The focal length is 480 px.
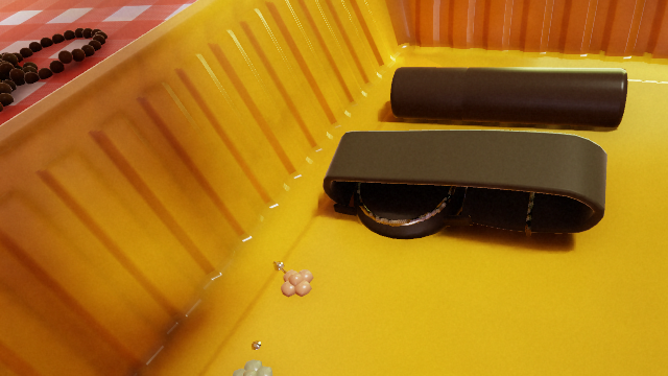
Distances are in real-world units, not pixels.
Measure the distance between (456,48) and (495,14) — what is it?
0.82 inches

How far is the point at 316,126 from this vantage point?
0.574 feet

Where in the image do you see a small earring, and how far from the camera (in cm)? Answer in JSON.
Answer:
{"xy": [294, 282], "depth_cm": 12.6}

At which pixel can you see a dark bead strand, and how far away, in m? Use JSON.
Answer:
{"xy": [43, 74], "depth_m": 0.276}

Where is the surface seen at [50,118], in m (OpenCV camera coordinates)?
(-0.063, -0.016, 0.108)

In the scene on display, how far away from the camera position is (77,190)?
0.11 m

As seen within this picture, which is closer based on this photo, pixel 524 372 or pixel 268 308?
pixel 524 372

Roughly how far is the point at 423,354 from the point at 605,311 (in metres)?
0.04

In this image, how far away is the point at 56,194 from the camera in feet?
0.35

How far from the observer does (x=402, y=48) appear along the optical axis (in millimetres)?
223

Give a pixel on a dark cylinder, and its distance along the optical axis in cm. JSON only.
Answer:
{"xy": [598, 97], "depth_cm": 14.7}

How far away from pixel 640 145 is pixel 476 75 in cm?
5.3

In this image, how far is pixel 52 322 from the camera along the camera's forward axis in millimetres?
106

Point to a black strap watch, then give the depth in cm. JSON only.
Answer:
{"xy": [553, 191], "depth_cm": 11.0}

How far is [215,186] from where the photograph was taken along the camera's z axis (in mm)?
140

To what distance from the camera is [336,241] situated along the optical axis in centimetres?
13.8

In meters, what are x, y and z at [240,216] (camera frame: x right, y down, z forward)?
(-0.028, 0.009, 0.146)

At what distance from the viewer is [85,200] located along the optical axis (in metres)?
0.11

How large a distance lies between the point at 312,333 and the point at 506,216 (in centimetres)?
5.9

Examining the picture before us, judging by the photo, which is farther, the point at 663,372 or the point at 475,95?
the point at 475,95

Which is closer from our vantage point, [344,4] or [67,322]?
[67,322]
